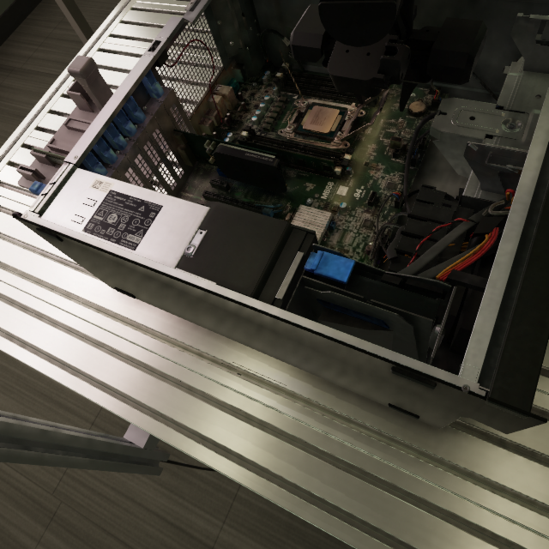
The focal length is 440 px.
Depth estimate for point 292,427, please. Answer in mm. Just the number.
451

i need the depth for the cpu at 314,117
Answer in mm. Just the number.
594

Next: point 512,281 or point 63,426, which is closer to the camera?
point 512,281

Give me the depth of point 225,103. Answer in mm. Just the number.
637

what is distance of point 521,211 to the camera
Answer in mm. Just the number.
320

